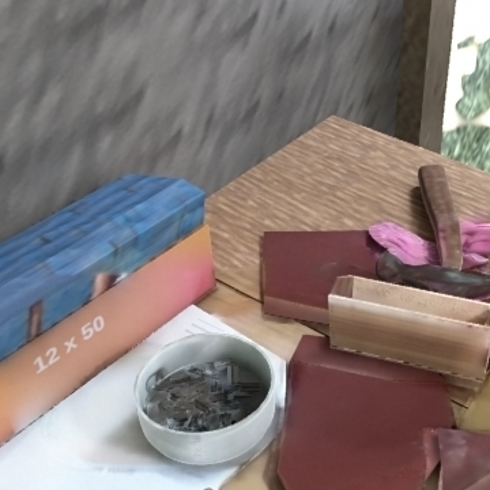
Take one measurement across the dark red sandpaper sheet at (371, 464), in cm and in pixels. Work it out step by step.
True size: about 10.3 cm
Opposite edges: (280, 444), (427, 477)
Size in the image = sqrt((427 - 280)^2 + (477 - 444)^2) = 151 px
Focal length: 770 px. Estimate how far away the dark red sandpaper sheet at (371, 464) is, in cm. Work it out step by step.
Distance from the camera = focal length * true size / size in the image = 770 * 10.3 / 151 = 52.5 cm
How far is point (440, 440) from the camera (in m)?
0.536
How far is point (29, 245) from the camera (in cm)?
55.4
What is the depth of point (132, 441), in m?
0.539
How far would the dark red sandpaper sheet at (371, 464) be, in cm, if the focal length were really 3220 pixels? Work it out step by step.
Distance from the camera = focal length * true size / size in the image = 3220 * 10.3 / 151 = 219.6 cm
